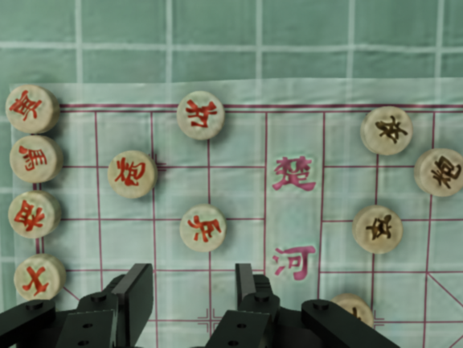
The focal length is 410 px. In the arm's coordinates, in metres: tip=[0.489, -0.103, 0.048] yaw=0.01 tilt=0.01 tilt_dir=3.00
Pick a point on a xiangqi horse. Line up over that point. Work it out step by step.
Xiangqi horse: at (42, 156)
Going straight down, the gripper lands at: (203, 253)
Offset right in the picture: about -0.081 m
Offset up in the picture: about 0.055 m
Picture right, in the arm's axes = (cos(yaw), sin(yaw)) = (cos(0.01), sin(0.01)) = (1.000, 0.010)
Picture up, in the arm's axes = (-sin(yaw), cos(yaw)) = (-0.010, 1.000)
Move = offset right * picture right + offset up * picture up = -0.081 * (1.000, 0.010) + 0.055 * (-0.010, 1.000) = (-0.082, 0.054) m
Target = tip + move = (0.489, -0.103) + (-0.082, 0.054) = (0.407, -0.049) m
Distance to move = sqrt((-0.082)^2 + 0.054^2) = 0.098 m
Lined up already (within 0.02 m)? 0.098 >= 0.02, so no
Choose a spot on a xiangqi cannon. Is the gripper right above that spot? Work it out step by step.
Xiangqi cannon: at (132, 181)
Going straight down, the gripper lands at: (203, 253)
Offset right in the picture: about -0.036 m
Offset up in the picture: about 0.041 m
Picture right, in the arm's axes = (cos(yaw), sin(yaw)) = (cos(0.01), sin(0.01)) = (1.000, 0.010)
Picture up, in the arm's axes = (-sin(yaw), cos(yaw)) = (-0.010, 1.000)
Move = offset right * picture right + offset up * picture up = -0.036 * (1.000, 0.010) + 0.041 * (-0.010, 1.000) = (-0.036, 0.041) m
Target = tip + move = (0.489, -0.103) + (-0.036, 0.041) = (0.453, -0.062) m
Distance to move = sqrt((-0.036)^2 + 0.041^2) = 0.055 m
Lined up (within 0.02 m)? 0.055 >= 0.02, so no
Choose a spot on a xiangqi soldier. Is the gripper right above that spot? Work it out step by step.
Xiangqi soldier: at (202, 220)
Going straight down, the gripper lands at: (203, 253)
Offset right in the picture: about 0.001 m
Offset up in the picture: about 0.021 m
Picture right, in the arm's axes = (cos(yaw), sin(yaw)) = (cos(0.01), sin(0.01)) = (1.000, 0.010)
Picture up, in the arm's axes = (-sin(yaw), cos(yaw)) = (-0.010, 1.000)
Move = offset right * picture right + offset up * picture up = 0.001 * (1.000, 0.010) + 0.021 * (-0.010, 1.000) = (0.001, 0.021) m
Target = tip + move = (0.489, -0.103) + (0.001, 0.021) = (0.490, -0.082) m
Distance to move = sqrt(0.001^2 + 0.021^2) = 0.021 m
Lined up (within 0.02 m)? 0.021 >= 0.02, so no
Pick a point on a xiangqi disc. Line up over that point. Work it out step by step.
Xiangqi disc: at (196, 114)
Going straight down, the gripper lands at: (203, 253)
Offset right in the picture: about -0.001 m
Offset up in the picture: about 0.076 m
Picture right, in the arm's axes = (cos(yaw), sin(yaw)) = (cos(0.01), sin(0.01)) = (1.000, 0.010)
Picture up, in the arm's axes = (-sin(yaw), cos(yaw)) = (-0.010, 1.000)
Move = offset right * picture right + offset up * picture up = -0.001 * (1.000, 0.010) + 0.076 * (-0.010, 1.000) = (-0.002, 0.076) m
Target = tip + move = (0.489, -0.103) + (-0.002, 0.076) = (0.487, -0.027) m
Distance to move = sqrt((-0.002)^2 + 0.076^2) = 0.076 m
Lined up already (within 0.02 m)? 0.076 >= 0.02, so no
